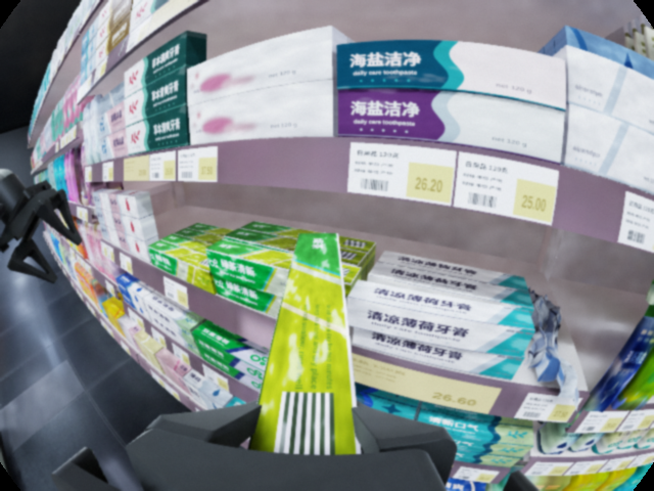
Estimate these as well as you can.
In terms of distance to the camera, which is greater: the green toothpaste box at <325, 400> or the spot at <152, 103>?

the spot at <152, 103>

In terms of distance to the camera, which is greater: the spot at <252, 93> or the spot at <304, 378>?

the spot at <252, 93>

In terms of distance to the camera, which is greater: the spot at <406, 271> or the spot at <104, 292>?

the spot at <104, 292>

distance from the spot at <304, 378> to the spot at <252, 93>? Round it. Say it as you would aloud.

eleven inches

How far does the spot at <191, 101> sit from the green toothpaste box at <325, 400>? Round it. Say it as you would aloud.

fourteen inches

does the camera sit more than 20 inches from the spot at <424, 346>
Yes or no?

no

